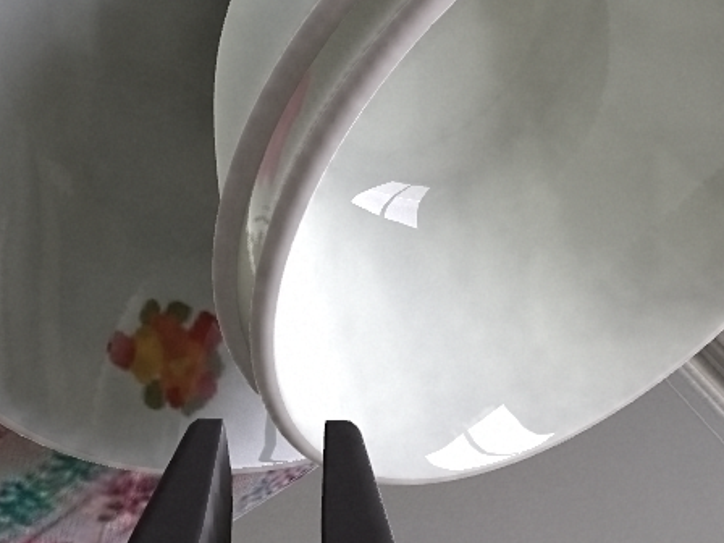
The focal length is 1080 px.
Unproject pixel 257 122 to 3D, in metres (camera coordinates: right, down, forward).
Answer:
(-0.011, -0.016, 0.117)

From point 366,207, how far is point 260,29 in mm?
60

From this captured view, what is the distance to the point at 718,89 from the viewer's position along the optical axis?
0.588 feet

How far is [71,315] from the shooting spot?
7.04 inches

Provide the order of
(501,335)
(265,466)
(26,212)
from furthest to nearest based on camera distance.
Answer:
(265,466) → (501,335) → (26,212)

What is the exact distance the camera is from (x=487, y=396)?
0.18 m

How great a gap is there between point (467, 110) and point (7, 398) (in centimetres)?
9.1

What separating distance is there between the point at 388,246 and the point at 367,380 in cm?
3.0

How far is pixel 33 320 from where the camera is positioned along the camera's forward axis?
0.17 meters

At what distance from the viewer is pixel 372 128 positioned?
0.18 m

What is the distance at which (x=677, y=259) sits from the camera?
0.19 meters

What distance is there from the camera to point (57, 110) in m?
0.17

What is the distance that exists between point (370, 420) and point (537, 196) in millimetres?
58

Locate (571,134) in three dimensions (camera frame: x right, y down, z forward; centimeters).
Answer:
(3.8, -2.5, 19.4)

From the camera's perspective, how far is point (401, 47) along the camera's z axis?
106 mm

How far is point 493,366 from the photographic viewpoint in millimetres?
184

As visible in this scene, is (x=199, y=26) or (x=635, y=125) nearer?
(x=199, y=26)

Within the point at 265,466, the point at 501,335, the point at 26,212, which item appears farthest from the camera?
the point at 265,466

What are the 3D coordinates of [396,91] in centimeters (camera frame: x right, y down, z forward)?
(0.6, -3.0, 17.9)

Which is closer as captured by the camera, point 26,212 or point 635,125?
point 26,212

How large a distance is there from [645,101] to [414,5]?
94mm

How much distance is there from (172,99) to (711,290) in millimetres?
97

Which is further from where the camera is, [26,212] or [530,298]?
[530,298]
